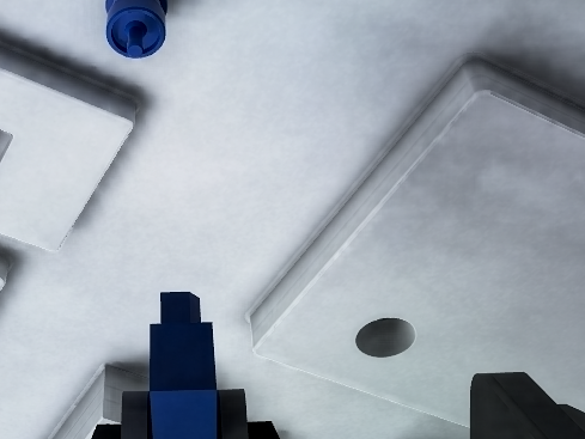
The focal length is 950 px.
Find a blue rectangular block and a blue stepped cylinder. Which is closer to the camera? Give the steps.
Blue rectangular block: pixel (183, 432), depth ≈ 17.8 cm
Blue stepped cylinder: pixel (129, 38), depth ≈ 20.4 cm
Depths: 17.8 < 20.4
Closer: blue rectangular block
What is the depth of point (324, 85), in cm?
23.4
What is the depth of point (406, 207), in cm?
24.0
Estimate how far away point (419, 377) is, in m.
0.283
